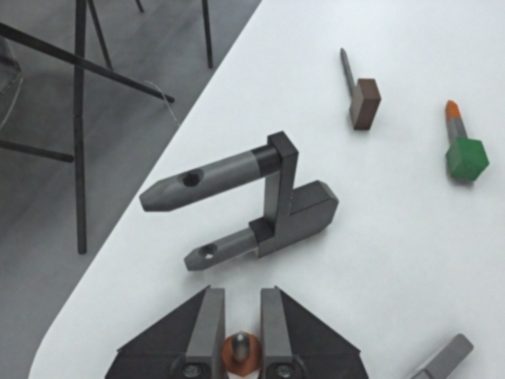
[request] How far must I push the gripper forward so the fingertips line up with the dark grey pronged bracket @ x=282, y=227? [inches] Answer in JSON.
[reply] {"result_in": 0.7}
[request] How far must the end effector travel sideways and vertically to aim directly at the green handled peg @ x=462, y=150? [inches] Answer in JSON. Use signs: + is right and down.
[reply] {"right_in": 4.0, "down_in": -2.3}
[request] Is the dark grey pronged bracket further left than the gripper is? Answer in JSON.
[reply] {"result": false}
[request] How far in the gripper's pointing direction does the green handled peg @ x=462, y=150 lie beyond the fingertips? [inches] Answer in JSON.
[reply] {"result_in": 2.1}
